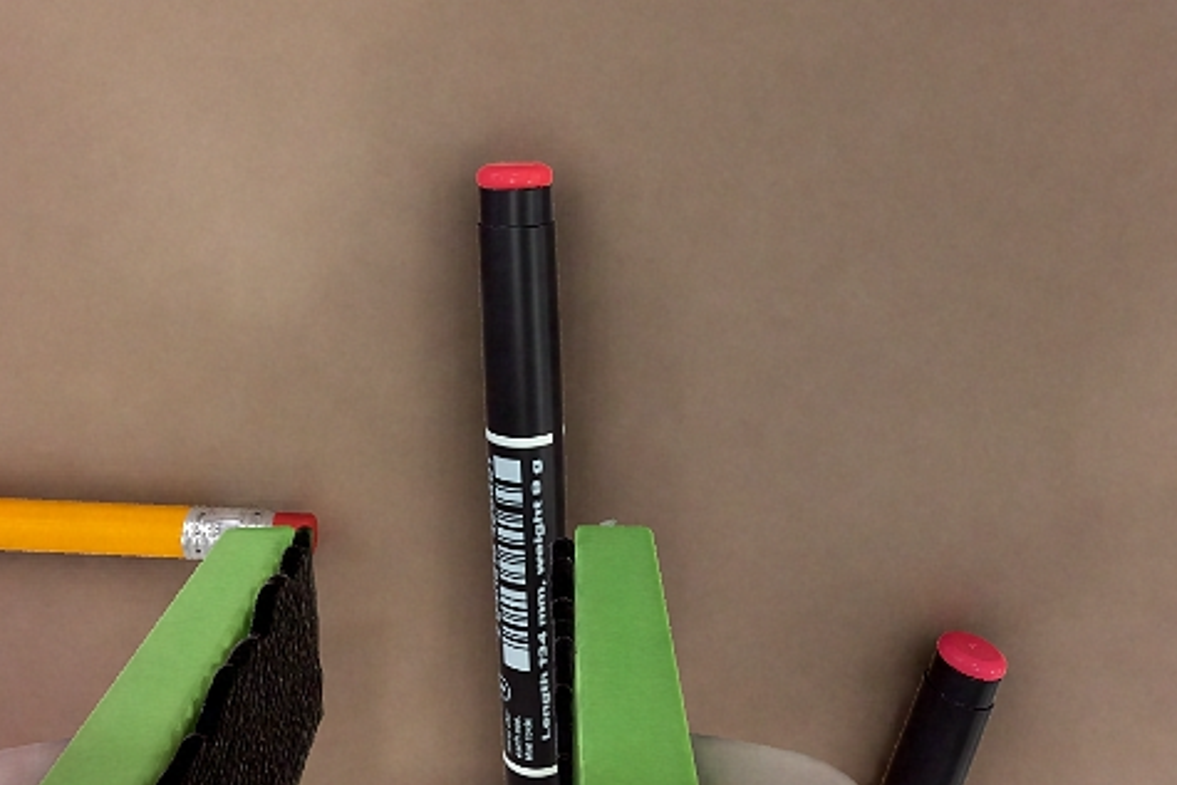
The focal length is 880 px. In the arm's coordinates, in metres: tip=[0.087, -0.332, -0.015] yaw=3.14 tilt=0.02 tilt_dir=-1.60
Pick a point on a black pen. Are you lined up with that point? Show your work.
Black pen: at (940, 697)
Going straight down, the gripper lands at: (474, 465)
Gap right in the picture ≈ 0.066 m
Gap up in the picture ≈ -0.032 m
Picture right, in the arm's axes = (cos(yaw), sin(yaw)) = (cos(3.14), sin(3.14)) = (-1.000, 0.002)
Picture up, in the arm's axes = (-sin(yaw), cos(yaw)) = (-0.002, -1.000)
Move = gap right * picture right + gap up * picture up = 0.066 * (-1.000, 0.002) + (-0.032) * (-0.002, -1.000) = (-0.066, 0.032) m
New position = tip + move = (0.087, -0.332) + (-0.066, 0.032) = (0.021, -0.300) m
Length of the move = sqrt((-0.066)^2 + 0.032^2) = 0.073 m
Lined up (within 0.02 m)? 0.073 >= 0.02, so no
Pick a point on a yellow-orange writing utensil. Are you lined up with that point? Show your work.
Yellow-orange writing utensil: at (152, 523)
Going straight down, the gripper lands at: (474, 465)
Gap right in the picture ≈ -0.044 m
Gap up in the picture ≈ -0.005 m
Picture right, in the arm's axes = (cos(yaw), sin(yaw)) = (cos(3.14), sin(3.14)) = (-1.000, 0.002)
Picture up, in the arm's axes = (-sin(yaw), cos(yaw)) = (-0.002, -1.000)
Move = gap right * picture right + gap up * picture up = -0.044 * (-1.000, 0.002) + (-0.005) * (-0.002, -1.000) = (0.044, 0.005) m
New position = tip + move = (0.087, -0.332) + (0.044, 0.005) = (0.131, -0.327) m
Length of the move = sqrt(0.044^2 + 0.005^2) = 0.044 m
Lined up (within 0.02 m)? 0.044 >= 0.02, so no
